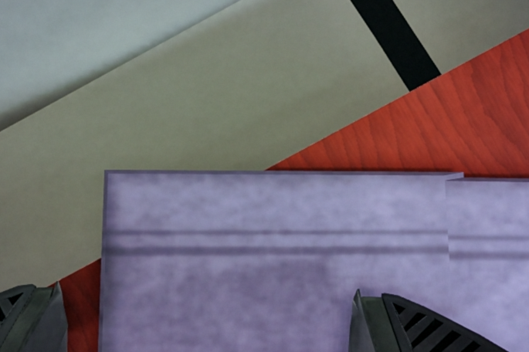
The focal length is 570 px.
[request] If the end effector should aim straight at the spot at (241, 122), what in-plane move is needed (meters)?
[reply] 0.005 m right, then 0.002 m up
[request] Tell me the sideways distance I'd have to cover to line up with the spot at (249, 188). I need it in meters.
[reply] 0.009 m right
[request] Compute the up-down displacement of the spot at (249, 188) from the gripper's pointing axis in the gripper's own frame.
A: 0.023 m down
B: 0.023 m up
[reply] B: 0.023 m up
[request] Still short of the spot at (241, 122) after the jaws advance 0.1 m straight ahead?
A: No
B: Yes
[reply] B: Yes
[request] Along the gripper's pointing direction, would the spot at (249, 188) lie beyond a 0.01 m advance?
A: No
B: Yes
[reply] B: Yes
